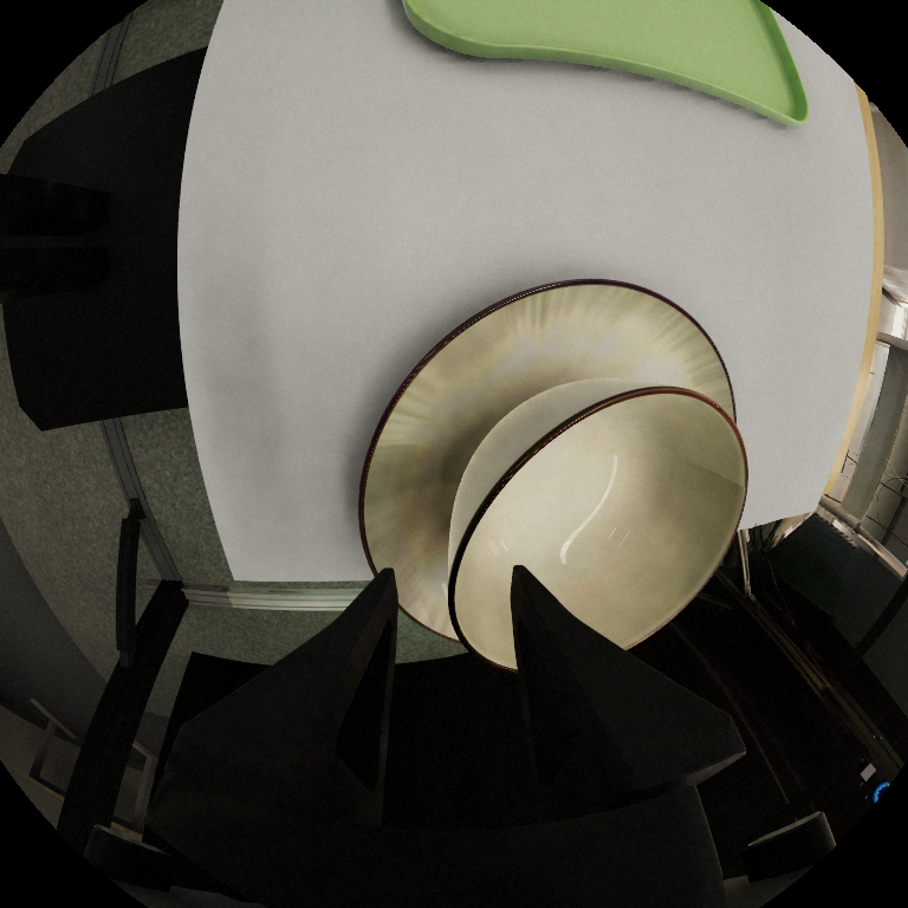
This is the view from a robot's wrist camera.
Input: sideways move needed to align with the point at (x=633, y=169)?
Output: Right 8.1 cm
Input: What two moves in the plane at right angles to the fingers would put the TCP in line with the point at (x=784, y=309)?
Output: Right 21.1 cm and up 9.4 cm
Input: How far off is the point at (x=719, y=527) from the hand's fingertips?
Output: 11.0 cm
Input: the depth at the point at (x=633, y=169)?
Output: 12.1 cm
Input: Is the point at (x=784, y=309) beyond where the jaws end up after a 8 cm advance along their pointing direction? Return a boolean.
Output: True
